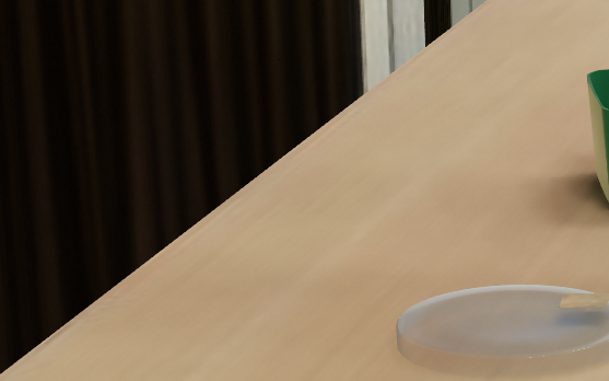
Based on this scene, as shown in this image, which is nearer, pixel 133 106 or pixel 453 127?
pixel 453 127

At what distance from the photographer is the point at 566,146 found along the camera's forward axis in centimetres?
155.3

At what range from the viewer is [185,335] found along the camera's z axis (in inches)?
50.54

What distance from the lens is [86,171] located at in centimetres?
213.4

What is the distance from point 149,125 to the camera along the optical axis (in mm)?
2162

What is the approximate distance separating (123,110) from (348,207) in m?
0.703

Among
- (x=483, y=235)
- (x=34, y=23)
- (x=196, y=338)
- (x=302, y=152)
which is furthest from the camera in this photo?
(x=34, y=23)

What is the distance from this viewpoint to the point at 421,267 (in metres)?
1.361

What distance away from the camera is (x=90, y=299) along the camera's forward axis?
2.155m

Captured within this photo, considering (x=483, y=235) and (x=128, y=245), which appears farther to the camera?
(x=128, y=245)

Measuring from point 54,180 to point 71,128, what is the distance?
3.8 cm

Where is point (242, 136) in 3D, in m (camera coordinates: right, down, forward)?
(-0.045, -0.040, 2.222)

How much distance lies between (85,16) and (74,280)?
187mm

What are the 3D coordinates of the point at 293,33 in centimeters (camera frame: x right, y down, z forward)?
(-0.8, -11.5, 223.7)

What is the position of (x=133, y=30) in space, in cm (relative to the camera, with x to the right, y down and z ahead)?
(-12.0, -11.3, 214.1)

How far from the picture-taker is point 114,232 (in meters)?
2.159

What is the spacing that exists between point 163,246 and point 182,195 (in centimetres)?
3.9

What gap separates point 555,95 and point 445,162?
0.145 meters

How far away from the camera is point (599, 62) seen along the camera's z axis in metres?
1.726

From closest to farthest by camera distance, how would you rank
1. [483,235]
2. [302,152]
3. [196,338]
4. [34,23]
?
[196,338] < [483,235] < [302,152] < [34,23]

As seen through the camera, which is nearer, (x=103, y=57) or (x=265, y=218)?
(x=265, y=218)

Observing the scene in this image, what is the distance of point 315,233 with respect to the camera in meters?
1.421

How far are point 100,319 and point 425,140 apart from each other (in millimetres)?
316
